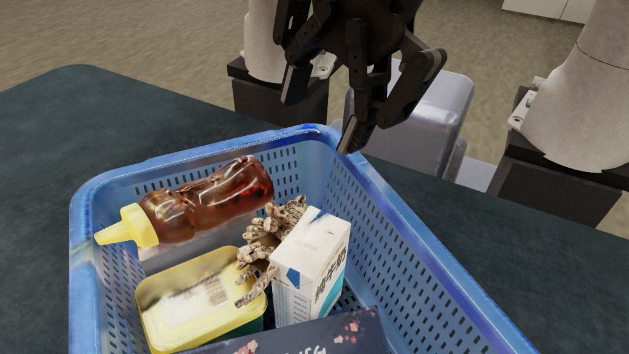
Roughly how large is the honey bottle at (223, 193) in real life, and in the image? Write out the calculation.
Physical size ≈ 10.8 cm
Edges: (151, 223), (268, 175)
Size in pixels = √((268 − 151)² + (223 − 175)²) = 126 px
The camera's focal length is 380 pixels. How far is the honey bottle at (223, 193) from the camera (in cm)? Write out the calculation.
Distance = focal length × physical size ÷ size in pixels = 380 × 10.8 ÷ 126 = 32.6 cm
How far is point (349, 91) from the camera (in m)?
0.682
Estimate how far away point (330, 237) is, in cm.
29.9
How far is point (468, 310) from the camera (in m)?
0.271
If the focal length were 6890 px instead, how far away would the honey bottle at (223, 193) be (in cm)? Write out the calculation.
Distance = focal length × physical size ÷ size in pixels = 6890 × 10.8 ÷ 126 = 590.6 cm
